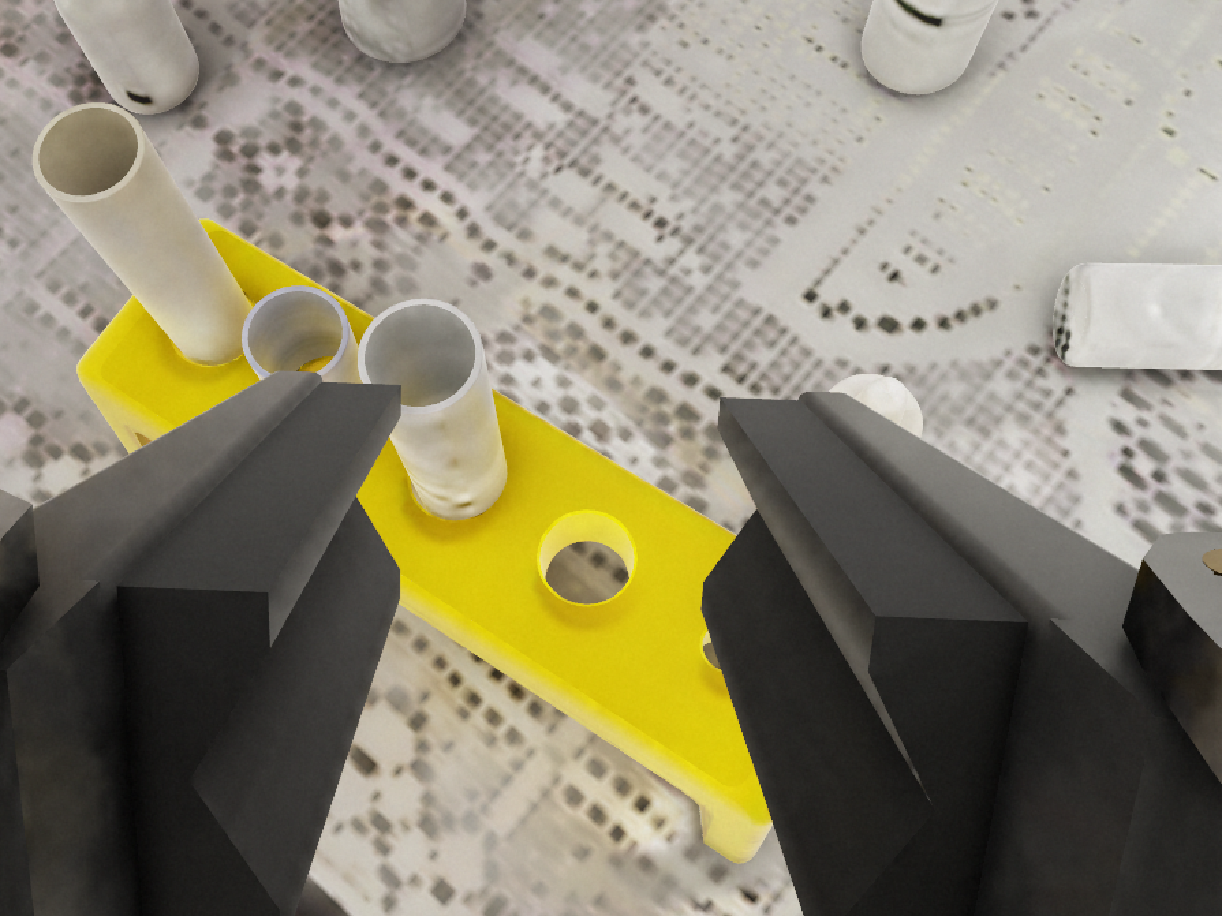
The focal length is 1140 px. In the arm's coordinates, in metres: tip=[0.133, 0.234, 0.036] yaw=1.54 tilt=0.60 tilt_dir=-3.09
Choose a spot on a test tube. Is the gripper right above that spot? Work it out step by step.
Test tube: pixel (112, 216)
Spot straight below the gripper: (569, 652)
Gap right in the image: about -0.066 m
Gap up in the image: about 0.052 m
Image right, in the arm's axes = (cos(yaw), sin(yaw)) = (cos(1.54), sin(1.54)) = (0.031, 1.000)
Image up, in the arm's axes = (-sin(yaw), cos(yaw)) = (-1.000, 0.031)
Move = gap right * image right + gap up * image up = -0.066 * (0.031, 1.000) + 0.052 * (-1.000, 0.031) = (-0.054, -0.064) m
Goal = tip + move = (0.133, 0.234) + (-0.054, -0.064) = (0.079, 0.170) m
Distance to move = sqrt((-0.054)^2 + (-0.064)^2) = 0.084 m
Lined up (within 0.02 m)? 0.084 >= 0.02, so no
